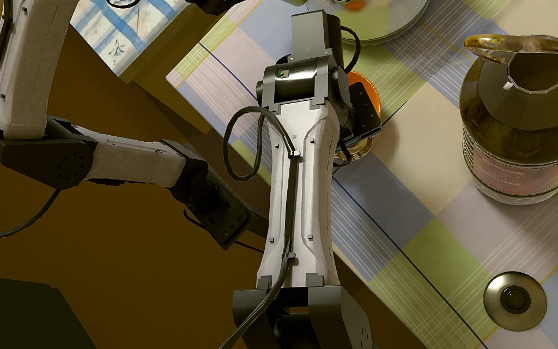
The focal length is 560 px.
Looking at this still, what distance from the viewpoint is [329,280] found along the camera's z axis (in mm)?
446

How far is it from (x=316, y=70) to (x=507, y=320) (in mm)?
502

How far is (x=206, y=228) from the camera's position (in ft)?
3.25

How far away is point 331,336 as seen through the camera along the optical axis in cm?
43.8

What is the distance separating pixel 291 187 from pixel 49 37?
30.2 cm

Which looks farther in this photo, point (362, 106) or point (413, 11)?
point (413, 11)

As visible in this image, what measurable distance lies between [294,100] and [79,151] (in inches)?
11.10

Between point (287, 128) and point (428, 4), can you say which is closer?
point (287, 128)

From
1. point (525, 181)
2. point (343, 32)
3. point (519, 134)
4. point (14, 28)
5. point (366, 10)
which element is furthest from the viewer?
point (343, 32)

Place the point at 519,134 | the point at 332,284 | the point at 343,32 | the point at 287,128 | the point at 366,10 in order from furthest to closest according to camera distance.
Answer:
the point at 343,32
the point at 366,10
the point at 519,134
the point at 287,128
the point at 332,284

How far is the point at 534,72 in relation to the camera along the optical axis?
60.8 cm

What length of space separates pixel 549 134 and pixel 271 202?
0.32 metres

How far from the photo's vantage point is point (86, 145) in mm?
657

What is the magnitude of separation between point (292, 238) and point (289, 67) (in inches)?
7.12

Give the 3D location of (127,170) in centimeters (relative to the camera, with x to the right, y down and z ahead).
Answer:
(-21.1, -0.6, 77.1)

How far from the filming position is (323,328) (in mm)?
434

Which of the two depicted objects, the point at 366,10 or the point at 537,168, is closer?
the point at 537,168

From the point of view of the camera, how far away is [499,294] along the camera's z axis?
0.81m

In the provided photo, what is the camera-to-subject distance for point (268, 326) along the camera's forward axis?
44.5cm

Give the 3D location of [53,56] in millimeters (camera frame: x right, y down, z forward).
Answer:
(-237, -123, 584)

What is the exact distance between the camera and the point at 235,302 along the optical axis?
0.45m

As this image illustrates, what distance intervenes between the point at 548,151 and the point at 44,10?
0.55 metres

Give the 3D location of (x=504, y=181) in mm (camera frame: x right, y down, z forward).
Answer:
(294, 9, 725)
